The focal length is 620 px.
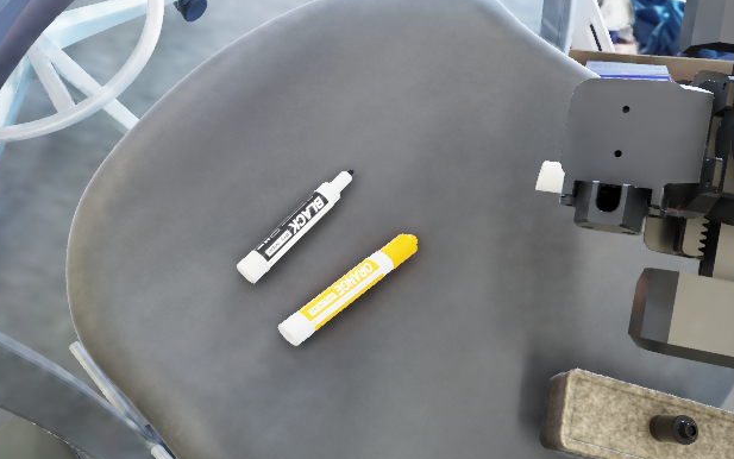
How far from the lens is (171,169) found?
50.2 cm

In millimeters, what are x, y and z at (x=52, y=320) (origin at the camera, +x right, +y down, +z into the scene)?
(-584, 169, 1154)

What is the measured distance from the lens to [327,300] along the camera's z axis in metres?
0.450

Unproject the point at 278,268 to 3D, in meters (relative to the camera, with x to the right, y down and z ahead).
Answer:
(-0.067, 0.030, 0.475)

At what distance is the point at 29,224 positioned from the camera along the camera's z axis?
1.206 m

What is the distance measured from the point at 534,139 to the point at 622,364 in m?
0.193

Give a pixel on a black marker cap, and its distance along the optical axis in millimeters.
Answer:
[683,434], 379 millimeters

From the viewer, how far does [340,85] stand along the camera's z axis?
1.775 feet

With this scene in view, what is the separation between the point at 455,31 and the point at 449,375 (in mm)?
299

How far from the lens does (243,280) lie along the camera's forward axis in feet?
1.534

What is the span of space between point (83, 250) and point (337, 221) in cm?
19.2

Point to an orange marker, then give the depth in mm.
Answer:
[295, 326], 439 mm

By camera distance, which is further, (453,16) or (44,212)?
(44,212)

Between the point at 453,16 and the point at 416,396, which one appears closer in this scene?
the point at 416,396

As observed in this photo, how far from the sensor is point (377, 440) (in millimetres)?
438

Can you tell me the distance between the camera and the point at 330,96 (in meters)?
0.537

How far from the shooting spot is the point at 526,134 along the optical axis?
526 millimetres

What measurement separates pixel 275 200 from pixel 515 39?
25.5 centimetres
